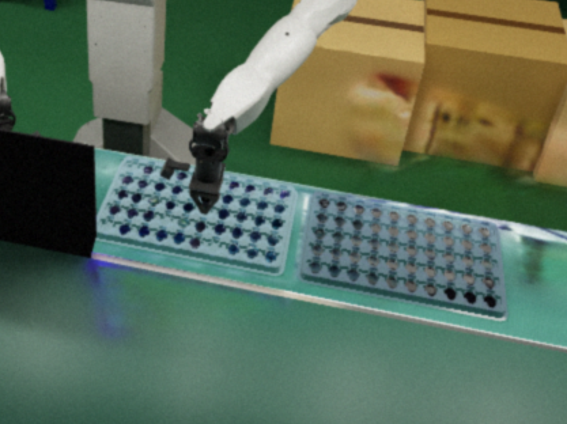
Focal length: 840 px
<question>Work out how long the plastic tray near (473, 267) is.
A) 0.4 m
B) 0.3 m
C) 0.6 m
D) 0.9 m</question>
<answer>A</answer>
<question>Straight-line distance, the plastic tray near (473, 267) to the light blue plastic tray near (112, 224)?
A) 0.8 m
B) 1.4 m</question>
<answer>A</answer>
<question>camera to the light blue plastic tray near (112, 224) distance pls
A) 8.2 m
B) 4.0 m
C) 1.9 m</question>
<answer>C</answer>
